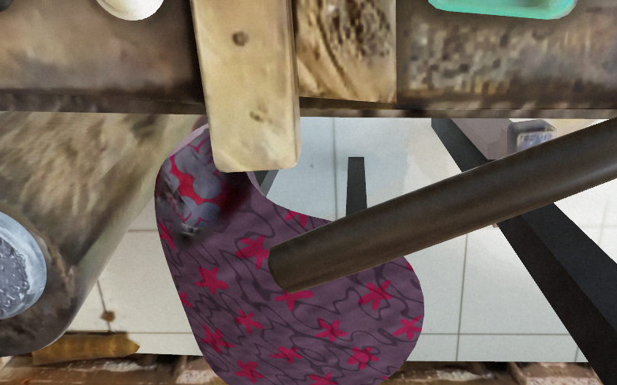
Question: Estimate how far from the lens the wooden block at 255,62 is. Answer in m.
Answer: ~0.146 m

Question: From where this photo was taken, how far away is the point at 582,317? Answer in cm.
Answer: ~31.3 cm

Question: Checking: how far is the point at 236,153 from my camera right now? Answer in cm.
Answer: ~15.9 cm

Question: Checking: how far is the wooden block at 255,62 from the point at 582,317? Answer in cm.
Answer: ~29.8 cm

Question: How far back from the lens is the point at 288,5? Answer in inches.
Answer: ~5.6 in

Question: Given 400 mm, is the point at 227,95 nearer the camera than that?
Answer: yes

